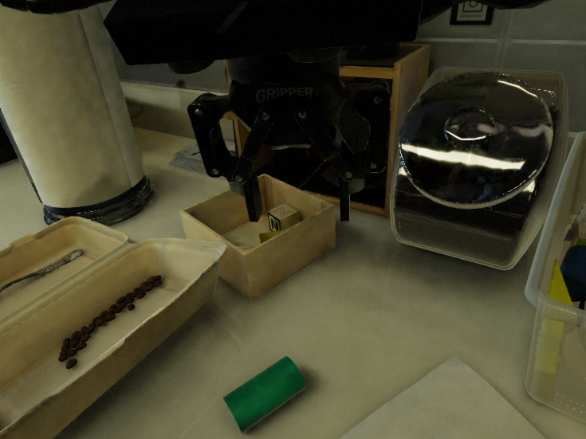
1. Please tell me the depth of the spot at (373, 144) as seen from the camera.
10.8 in
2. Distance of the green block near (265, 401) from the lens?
11.5 in
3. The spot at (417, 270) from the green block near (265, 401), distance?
9.2 in
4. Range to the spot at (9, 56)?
17.3 in
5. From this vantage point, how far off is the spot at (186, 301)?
13.7 in
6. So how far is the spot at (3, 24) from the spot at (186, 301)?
14.4 in
